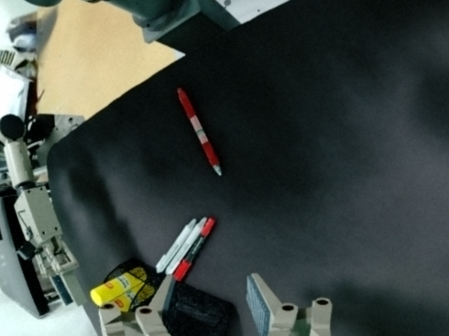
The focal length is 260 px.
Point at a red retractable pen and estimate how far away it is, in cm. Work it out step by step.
Location: (189, 107)
Endpoints: (178, 88), (220, 174)
Size in the image = √((220 - 178)² + (174 - 88)²) = 96 px
Actual size ≈ 14.4 cm
Depth = focal length · actual size / size in the image = 260 · 14.4 / 96 = 39.0 cm
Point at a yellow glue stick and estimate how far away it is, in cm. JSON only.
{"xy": [124, 281], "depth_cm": 39.9}
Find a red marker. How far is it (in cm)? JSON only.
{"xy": [186, 265], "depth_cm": 38.3}
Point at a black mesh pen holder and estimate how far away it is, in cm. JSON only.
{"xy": [186, 323], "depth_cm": 38.6}
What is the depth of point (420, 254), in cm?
21.8
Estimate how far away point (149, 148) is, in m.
0.43
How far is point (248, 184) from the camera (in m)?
0.34
